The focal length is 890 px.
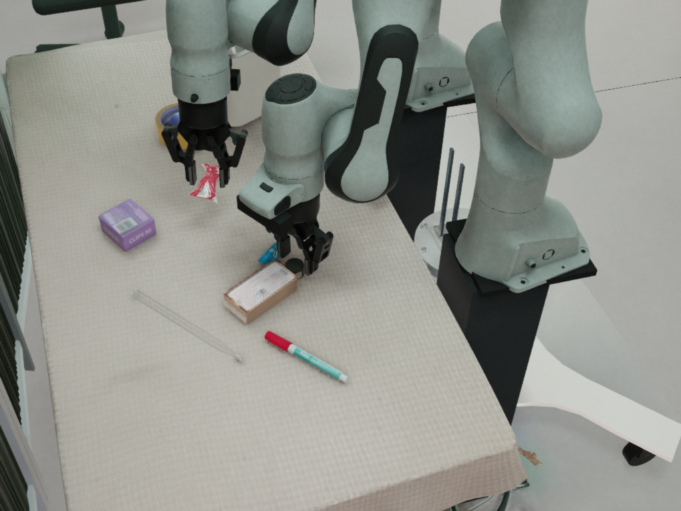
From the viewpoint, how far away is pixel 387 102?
3.668 ft

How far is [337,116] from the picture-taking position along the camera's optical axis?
1224 millimetres

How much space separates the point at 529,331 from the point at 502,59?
1.750ft

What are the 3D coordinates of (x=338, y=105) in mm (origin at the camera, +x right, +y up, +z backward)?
(-2, 206, -1224)

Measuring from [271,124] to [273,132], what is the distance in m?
0.01

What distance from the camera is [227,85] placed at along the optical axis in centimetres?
134.6

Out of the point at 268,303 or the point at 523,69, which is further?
the point at 268,303

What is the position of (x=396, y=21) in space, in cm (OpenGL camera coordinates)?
(6.8, 28.2, -107.5)

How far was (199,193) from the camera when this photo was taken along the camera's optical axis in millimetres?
1453

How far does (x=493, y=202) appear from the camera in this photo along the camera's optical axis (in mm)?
1363

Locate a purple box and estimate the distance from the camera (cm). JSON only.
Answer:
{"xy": [132, 219], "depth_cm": 150.0}

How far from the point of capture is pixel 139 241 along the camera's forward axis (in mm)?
1505

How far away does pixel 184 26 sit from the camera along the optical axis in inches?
49.49

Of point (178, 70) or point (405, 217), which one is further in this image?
point (405, 217)

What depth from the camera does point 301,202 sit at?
131.3 cm

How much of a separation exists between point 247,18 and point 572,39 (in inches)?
18.18

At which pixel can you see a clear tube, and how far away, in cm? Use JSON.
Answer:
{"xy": [195, 329], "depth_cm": 136.3}

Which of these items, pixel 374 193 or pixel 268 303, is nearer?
pixel 374 193

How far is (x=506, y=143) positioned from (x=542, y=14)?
0.24 meters
